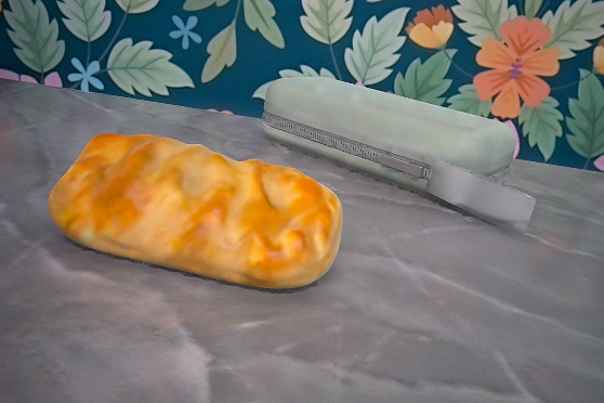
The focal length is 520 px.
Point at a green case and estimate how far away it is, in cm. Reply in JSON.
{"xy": [427, 151], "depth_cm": 29.8}
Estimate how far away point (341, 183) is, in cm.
31.3
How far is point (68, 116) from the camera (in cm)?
36.2
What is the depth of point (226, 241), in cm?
18.2
